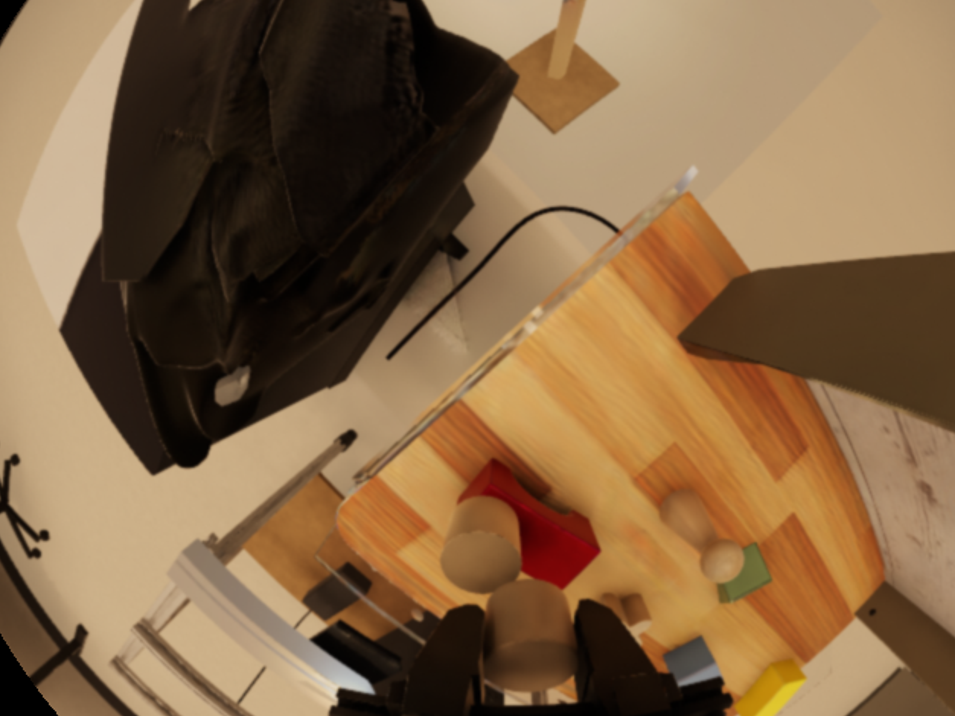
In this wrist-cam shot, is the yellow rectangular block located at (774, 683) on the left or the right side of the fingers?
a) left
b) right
b) right
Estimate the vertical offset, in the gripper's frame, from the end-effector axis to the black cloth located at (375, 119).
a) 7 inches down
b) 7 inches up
b) 7 inches up
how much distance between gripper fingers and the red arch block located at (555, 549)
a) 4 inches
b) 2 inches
b) 2 inches
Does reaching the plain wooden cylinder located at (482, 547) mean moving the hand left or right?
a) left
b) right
a) left
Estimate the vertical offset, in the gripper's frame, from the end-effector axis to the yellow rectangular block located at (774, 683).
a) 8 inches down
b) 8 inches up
a) 8 inches down
